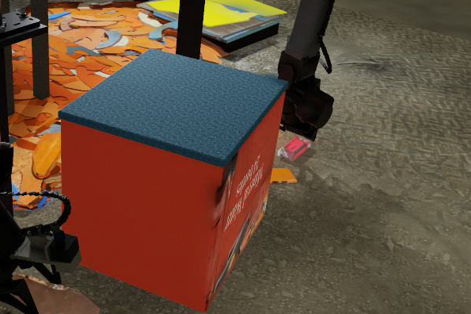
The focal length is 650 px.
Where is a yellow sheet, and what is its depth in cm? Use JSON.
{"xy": [233, 2], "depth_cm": 245.5}
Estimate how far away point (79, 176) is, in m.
1.138
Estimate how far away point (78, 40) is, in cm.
204.4
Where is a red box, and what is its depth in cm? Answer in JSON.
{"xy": [148, 178], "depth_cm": 107.2}
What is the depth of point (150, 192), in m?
1.083
